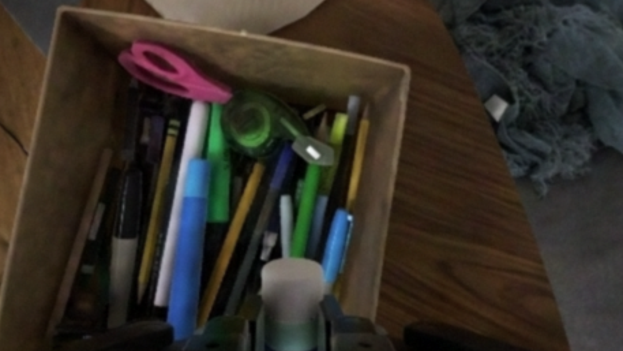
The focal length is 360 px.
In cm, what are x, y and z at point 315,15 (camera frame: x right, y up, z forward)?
(0.3, 13.9, 31.3)

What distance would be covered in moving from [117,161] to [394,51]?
25.0 cm

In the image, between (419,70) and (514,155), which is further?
(514,155)

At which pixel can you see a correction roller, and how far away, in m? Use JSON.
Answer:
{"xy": [255, 122], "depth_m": 0.245}

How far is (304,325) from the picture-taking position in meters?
0.126

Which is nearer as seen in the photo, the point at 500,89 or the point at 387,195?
the point at 387,195

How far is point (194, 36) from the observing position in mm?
208

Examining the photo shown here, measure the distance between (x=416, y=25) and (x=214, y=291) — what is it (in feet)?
0.903

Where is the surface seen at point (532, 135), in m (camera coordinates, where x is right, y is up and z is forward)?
(0.435, 0.078, 0.722)

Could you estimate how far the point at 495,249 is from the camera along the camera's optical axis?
0.313 meters

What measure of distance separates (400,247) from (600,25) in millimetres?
746

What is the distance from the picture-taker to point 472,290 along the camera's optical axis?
1.014 ft

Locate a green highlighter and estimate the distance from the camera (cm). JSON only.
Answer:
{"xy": [217, 202], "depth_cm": 24.2}

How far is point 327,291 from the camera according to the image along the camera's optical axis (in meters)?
0.243

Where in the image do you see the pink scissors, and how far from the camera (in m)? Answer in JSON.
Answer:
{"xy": [198, 89], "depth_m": 0.247}

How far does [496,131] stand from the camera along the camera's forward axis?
720 millimetres

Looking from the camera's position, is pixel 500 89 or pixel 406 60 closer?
pixel 406 60

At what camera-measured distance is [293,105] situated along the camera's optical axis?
0.302 meters

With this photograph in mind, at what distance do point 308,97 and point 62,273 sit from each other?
0.705ft

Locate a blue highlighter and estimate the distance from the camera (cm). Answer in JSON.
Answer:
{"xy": [186, 305], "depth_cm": 21.5}

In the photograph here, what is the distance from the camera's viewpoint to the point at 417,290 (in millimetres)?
306
